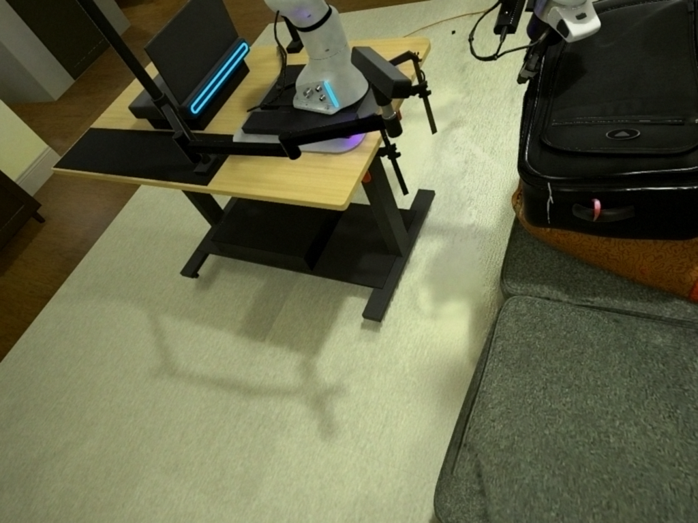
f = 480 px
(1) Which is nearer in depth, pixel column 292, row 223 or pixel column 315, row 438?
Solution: Pixel column 315, row 438
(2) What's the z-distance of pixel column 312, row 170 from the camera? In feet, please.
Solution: 4.2 ft
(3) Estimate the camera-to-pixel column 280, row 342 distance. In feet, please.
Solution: 6.2 ft
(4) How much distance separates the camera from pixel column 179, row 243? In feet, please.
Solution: 8.1 ft
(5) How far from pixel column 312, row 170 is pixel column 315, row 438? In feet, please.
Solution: 2.9 ft
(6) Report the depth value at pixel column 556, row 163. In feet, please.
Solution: 3.0 ft
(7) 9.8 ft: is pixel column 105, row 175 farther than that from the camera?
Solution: No
